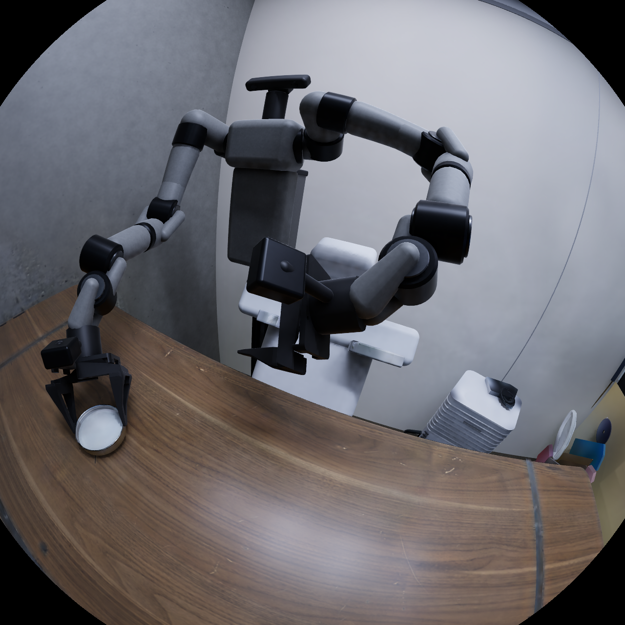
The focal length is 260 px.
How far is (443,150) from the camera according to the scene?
13.76 inches

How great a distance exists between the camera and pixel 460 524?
22.5cm

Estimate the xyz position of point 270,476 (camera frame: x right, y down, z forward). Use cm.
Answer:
(-5.4, 21.1, 28.2)

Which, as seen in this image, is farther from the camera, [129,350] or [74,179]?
[74,179]

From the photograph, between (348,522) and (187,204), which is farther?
(187,204)

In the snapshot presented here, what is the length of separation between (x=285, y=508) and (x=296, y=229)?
78.1 cm

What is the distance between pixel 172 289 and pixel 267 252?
1.067 m

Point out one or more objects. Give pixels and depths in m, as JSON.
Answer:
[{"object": "round white lid", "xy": [95, 432], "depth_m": 0.246}]

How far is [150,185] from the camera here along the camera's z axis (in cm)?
74.7

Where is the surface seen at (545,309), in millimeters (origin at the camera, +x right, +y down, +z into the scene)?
(1041, -12, 823)

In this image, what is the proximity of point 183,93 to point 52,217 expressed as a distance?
0.673 metres

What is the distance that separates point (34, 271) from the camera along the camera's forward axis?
42.7 centimetres

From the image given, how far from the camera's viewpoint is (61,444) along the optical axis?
21.2 cm

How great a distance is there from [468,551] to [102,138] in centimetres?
124.5

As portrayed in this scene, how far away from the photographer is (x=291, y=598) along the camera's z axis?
5.74 inches

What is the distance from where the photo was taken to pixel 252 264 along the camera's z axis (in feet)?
0.625

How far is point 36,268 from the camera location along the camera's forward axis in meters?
0.432

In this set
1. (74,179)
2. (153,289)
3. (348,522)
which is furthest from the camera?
(153,289)
